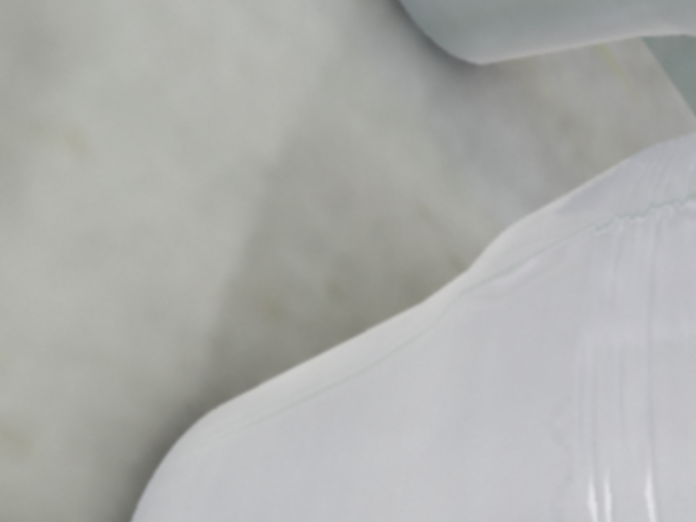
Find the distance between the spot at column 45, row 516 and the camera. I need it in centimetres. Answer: 18.3 cm.
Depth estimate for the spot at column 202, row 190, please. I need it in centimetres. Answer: 23.1 cm.
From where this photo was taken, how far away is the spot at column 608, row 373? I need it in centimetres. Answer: 11.3 cm.
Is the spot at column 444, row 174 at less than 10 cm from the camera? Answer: No.
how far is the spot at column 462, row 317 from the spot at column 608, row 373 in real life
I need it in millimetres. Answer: 32 mm.
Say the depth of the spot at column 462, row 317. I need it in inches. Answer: 5.6 in.
